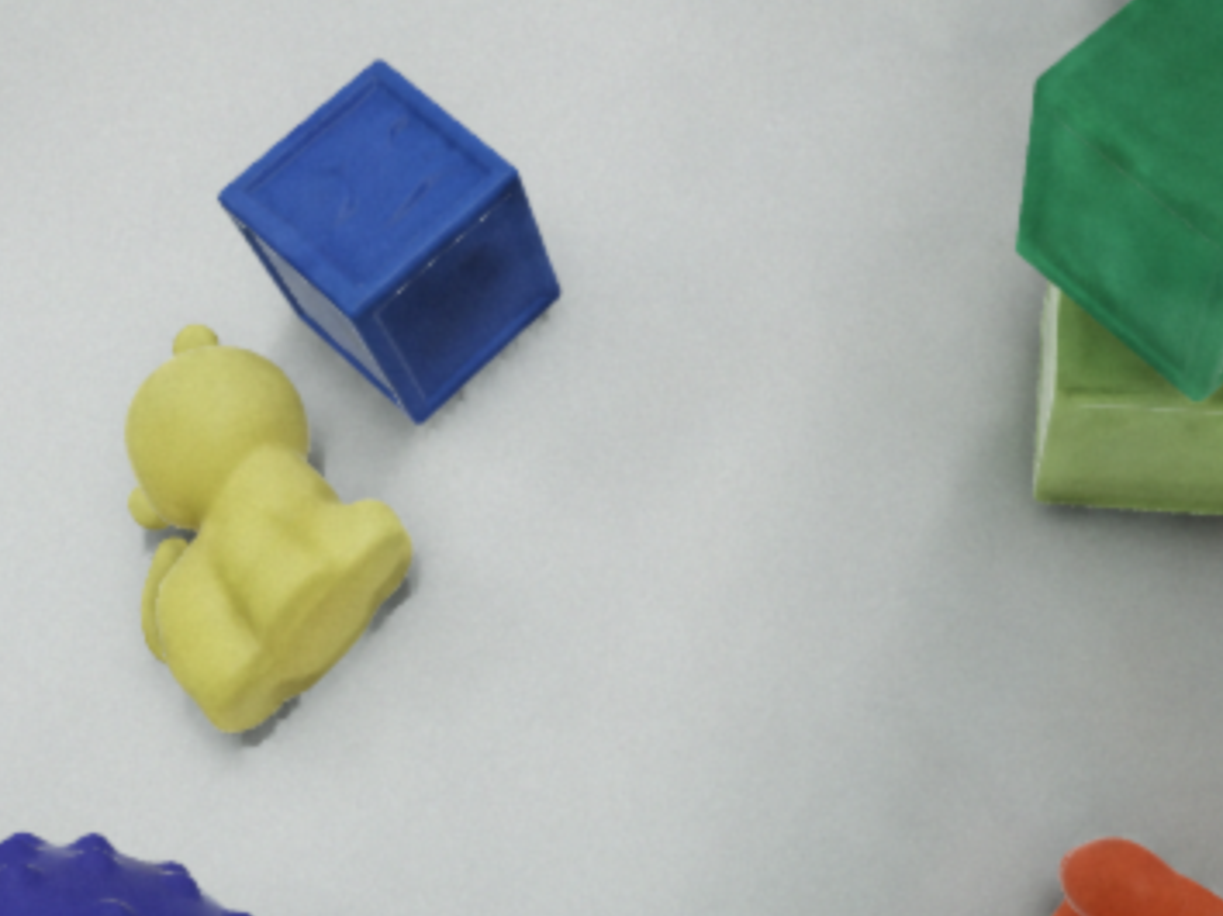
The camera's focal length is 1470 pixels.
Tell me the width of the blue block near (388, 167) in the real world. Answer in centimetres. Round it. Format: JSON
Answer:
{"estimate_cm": 7}
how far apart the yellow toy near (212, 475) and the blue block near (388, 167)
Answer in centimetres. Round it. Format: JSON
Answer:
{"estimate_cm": 9}
